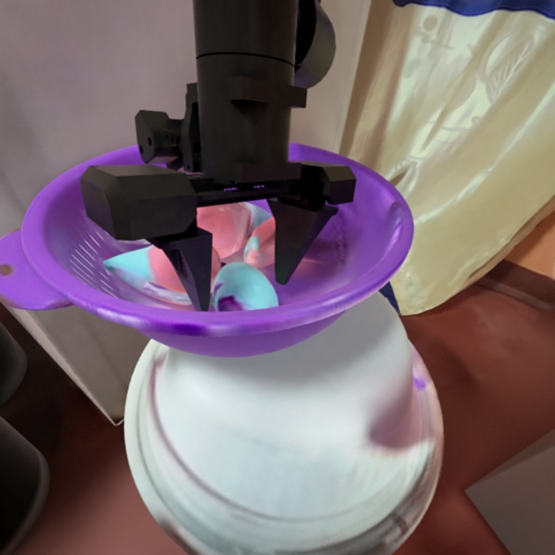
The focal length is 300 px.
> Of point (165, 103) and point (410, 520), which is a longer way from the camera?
point (165, 103)
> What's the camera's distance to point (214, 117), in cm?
16.6
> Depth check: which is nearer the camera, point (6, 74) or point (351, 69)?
point (6, 74)
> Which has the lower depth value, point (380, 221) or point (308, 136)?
point (380, 221)
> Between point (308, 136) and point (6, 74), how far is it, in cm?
51.5
